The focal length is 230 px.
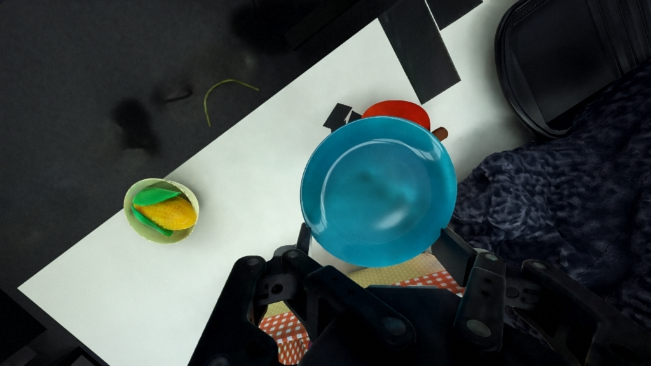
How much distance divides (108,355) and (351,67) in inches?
22.24

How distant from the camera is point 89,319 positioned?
34.5 centimetres

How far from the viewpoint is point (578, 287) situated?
0.302 feet

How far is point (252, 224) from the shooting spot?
0.305 meters

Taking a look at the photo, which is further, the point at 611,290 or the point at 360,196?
the point at 611,290

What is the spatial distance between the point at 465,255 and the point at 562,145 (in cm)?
21.0

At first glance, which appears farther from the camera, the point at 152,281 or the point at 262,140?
the point at 152,281

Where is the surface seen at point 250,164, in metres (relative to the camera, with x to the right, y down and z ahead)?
(-0.094, -0.024, 0.284)

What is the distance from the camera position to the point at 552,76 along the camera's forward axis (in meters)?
0.255

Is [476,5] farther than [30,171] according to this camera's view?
No

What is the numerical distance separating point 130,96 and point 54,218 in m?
0.771

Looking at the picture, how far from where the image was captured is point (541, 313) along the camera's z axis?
107 millimetres

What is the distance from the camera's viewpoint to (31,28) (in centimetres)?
93.4

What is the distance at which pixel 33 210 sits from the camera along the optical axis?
3.724 feet

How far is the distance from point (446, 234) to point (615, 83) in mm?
280

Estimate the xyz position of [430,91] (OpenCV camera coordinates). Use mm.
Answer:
(121, -106, 262)

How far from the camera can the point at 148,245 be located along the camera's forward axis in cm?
31.3
